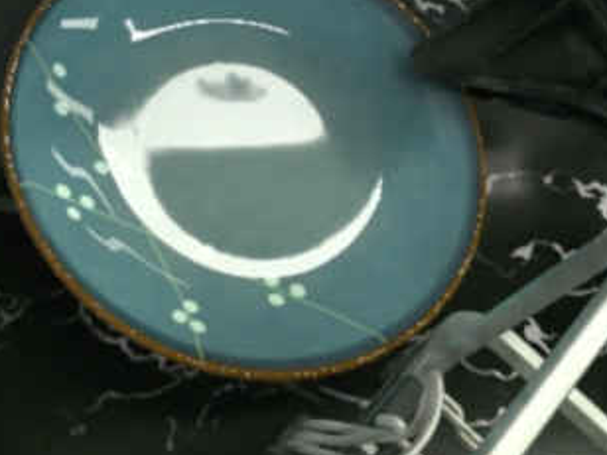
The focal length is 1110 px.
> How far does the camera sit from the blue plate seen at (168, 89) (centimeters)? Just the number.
49
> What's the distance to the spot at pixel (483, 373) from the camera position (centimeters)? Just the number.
52
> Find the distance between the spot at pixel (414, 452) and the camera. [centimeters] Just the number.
35
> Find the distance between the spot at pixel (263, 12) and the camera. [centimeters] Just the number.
52
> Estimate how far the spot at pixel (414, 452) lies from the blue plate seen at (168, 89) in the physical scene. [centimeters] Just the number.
22
